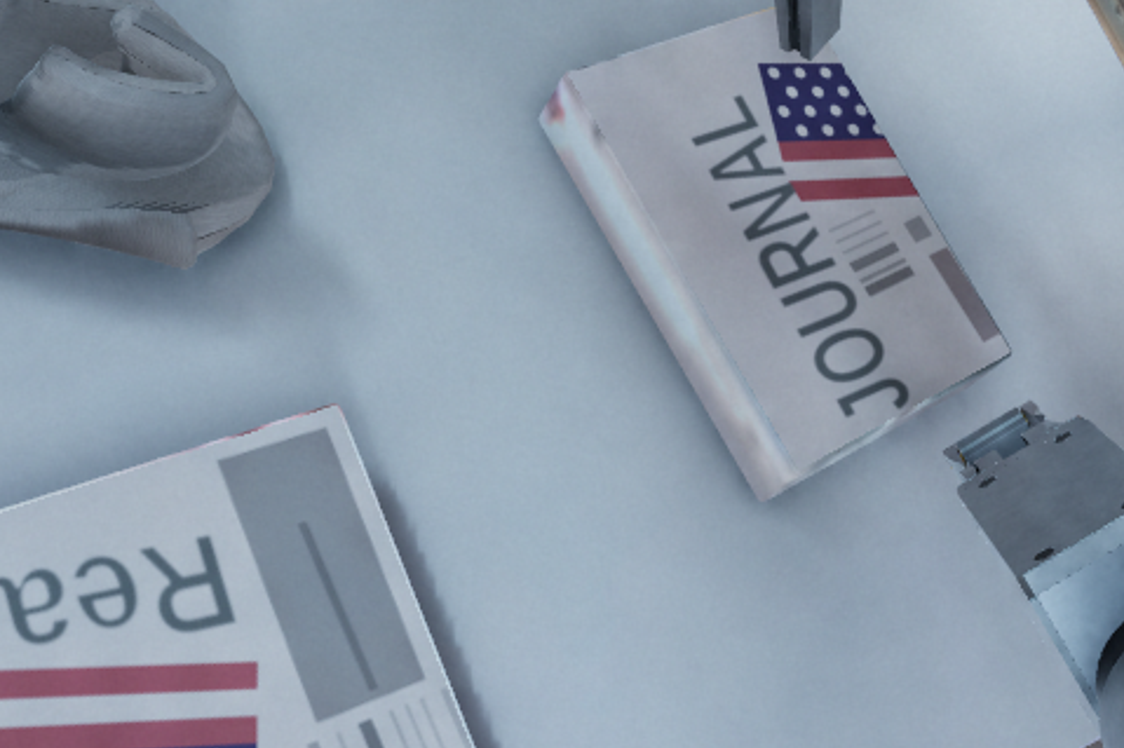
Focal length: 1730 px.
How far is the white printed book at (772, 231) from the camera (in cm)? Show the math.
Real span ≈ 17.1 cm
Edges: (663, 42), (888, 431)
Apparent span = sqrt((888 - 663)^2 + (431 - 42)^2) = 449 px
Depth = focal length * real span / apparent span = 1730 * 17.1 / 449 = 65.9 cm
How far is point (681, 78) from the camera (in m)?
0.656
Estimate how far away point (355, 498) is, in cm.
54.2
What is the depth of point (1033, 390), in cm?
72.0
